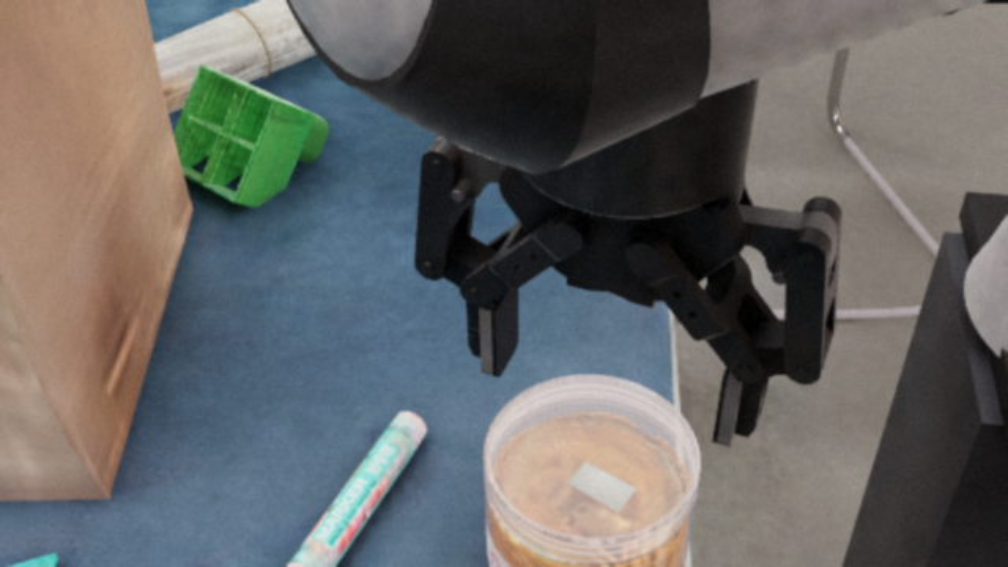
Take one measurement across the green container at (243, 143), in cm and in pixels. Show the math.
True span ~ 7.2 cm
Edge pixels: (181, 114), (294, 167)
Span in the image = sqrt((294 - 181)**2 + (167 - 114)**2) = 125 px
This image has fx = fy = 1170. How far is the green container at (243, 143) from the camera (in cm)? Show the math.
Depth = focal length * true span / span in the image = 1170 * 7.2 / 125 = 67.4 cm
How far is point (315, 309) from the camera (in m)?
0.608
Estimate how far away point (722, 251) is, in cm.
36.9
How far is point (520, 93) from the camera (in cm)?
16.3
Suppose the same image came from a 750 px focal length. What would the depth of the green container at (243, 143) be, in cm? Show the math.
Depth = focal length * true span / span in the image = 750 * 7.2 / 125 = 43.2 cm
